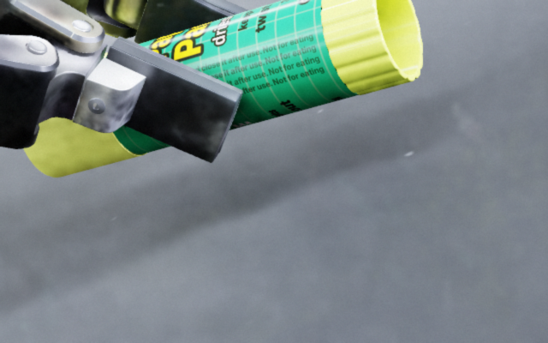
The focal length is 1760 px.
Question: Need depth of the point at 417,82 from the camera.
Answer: I'd estimate 20.4 inches.

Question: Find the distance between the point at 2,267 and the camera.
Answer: It's roughly 21.0 inches from the lens.

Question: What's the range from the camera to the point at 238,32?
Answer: Looks like 18.3 inches.

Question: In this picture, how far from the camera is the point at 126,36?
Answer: Depth: 19.9 inches.

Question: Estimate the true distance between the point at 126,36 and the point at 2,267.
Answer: They're about 3.3 inches apart.

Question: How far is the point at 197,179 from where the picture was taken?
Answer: It's 20.7 inches away.

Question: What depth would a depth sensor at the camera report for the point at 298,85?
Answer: The point at 298,85 sits about 18.0 inches away.

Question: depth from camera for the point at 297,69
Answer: The camera is 17.9 inches from the point at 297,69.

